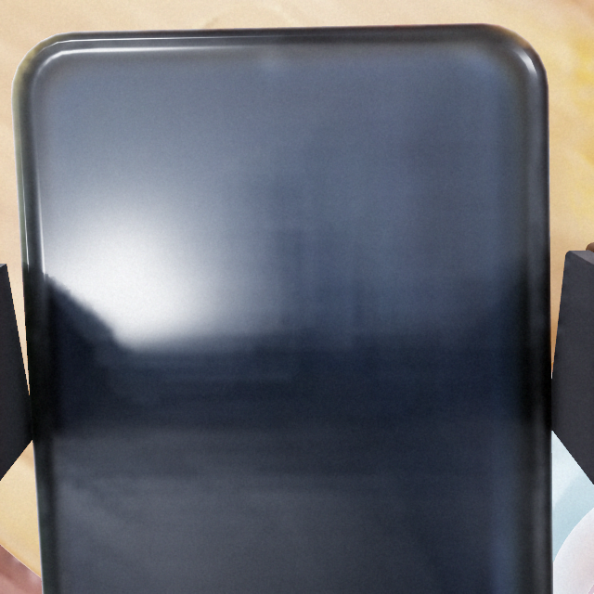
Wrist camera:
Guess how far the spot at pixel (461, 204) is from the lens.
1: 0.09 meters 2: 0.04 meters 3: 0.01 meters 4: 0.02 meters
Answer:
1
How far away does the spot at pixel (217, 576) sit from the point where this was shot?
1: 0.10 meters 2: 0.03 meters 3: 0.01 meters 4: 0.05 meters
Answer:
1
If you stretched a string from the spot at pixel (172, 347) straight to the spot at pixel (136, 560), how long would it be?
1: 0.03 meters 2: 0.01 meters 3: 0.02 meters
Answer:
1
